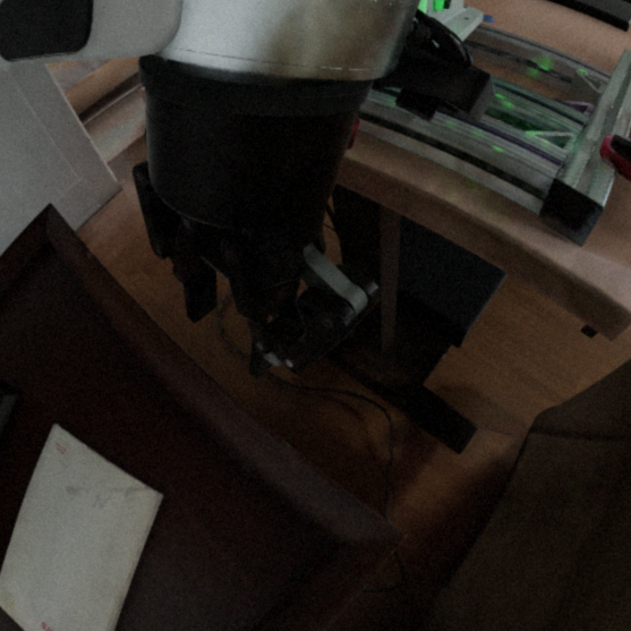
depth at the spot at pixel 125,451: 25 centimetres
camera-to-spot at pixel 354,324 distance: 14 centimetres
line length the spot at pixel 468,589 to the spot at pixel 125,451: 62 centimetres
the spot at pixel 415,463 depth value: 81 centimetres
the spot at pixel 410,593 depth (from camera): 66 centimetres
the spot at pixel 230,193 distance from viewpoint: 11 centimetres
